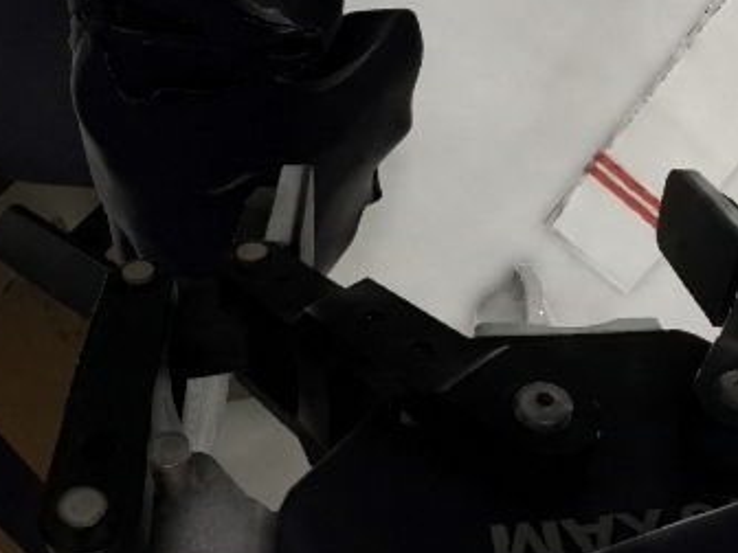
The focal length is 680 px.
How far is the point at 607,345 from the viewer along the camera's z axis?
0.312 feet

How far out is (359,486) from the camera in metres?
0.074

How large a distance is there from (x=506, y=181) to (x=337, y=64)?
1.111 ft

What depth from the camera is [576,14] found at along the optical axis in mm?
560

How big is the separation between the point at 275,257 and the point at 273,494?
1335 millimetres

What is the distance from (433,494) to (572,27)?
1.904ft

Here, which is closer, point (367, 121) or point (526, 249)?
point (367, 121)

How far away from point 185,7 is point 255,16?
2.7cm

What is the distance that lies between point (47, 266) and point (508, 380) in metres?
0.860

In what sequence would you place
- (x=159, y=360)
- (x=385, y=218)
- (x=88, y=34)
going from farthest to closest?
(x=385, y=218)
(x=88, y=34)
(x=159, y=360)

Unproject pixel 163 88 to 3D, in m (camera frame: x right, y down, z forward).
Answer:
(-0.077, -0.069, 0.237)

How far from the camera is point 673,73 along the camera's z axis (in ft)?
1.908

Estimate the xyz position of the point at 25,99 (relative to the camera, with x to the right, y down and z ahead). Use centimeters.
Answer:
(-49.3, -24.3, 86.1)

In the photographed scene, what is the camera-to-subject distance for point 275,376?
11.7cm

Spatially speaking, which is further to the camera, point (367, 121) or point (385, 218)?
point (385, 218)

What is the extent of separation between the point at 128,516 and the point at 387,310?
0.043 metres

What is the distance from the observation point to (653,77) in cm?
59.2

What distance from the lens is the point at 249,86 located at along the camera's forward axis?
0.249 meters

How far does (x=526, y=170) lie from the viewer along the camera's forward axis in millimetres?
642

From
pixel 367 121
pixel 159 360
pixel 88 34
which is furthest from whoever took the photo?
pixel 367 121

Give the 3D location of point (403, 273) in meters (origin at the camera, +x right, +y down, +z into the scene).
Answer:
(0.035, -0.003, 0.701)

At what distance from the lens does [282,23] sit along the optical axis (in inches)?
10.14
